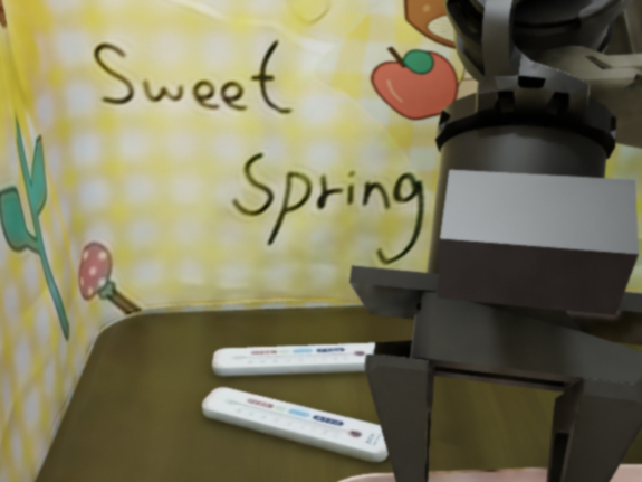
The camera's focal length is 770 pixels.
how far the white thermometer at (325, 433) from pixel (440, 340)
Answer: The estimated distance from pixel (440, 340) to the white thermometer at (325, 433) is 301 millimetres.
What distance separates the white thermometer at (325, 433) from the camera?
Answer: The camera is separated from the white thermometer at (325, 433) by 529 millimetres.
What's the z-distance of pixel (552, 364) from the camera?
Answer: In camera coordinates, pixel (552, 364) has a depth of 241 millimetres.
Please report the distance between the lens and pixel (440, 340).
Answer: The camera sees pixel (440, 340) at a depth of 247 millimetres.
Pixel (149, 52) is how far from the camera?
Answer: Pixel (149, 52) lies at roughly 598 millimetres from the camera.
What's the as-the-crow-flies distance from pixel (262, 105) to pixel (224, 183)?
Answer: The direct distance between pixel (262, 105) and pixel (224, 183) works out to 77 millimetres.
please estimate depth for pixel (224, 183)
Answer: The camera depth at pixel (224, 183) is 639 millimetres.
